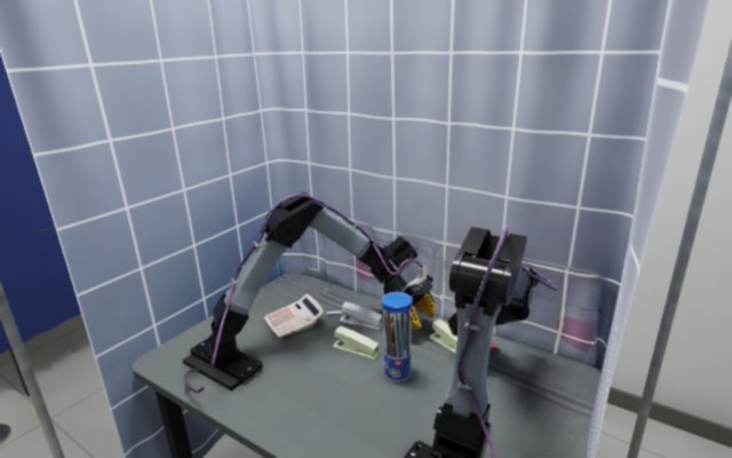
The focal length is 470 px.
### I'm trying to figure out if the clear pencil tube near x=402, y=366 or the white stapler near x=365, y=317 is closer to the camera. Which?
the clear pencil tube

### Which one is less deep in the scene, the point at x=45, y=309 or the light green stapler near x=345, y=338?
the light green stapler near x=345, y=338

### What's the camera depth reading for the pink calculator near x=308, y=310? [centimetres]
134.1 cm

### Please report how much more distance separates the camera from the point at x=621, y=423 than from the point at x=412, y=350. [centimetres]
71.7 cm

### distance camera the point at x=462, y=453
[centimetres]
79.1 cm

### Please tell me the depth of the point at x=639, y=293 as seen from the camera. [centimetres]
180.6 cm

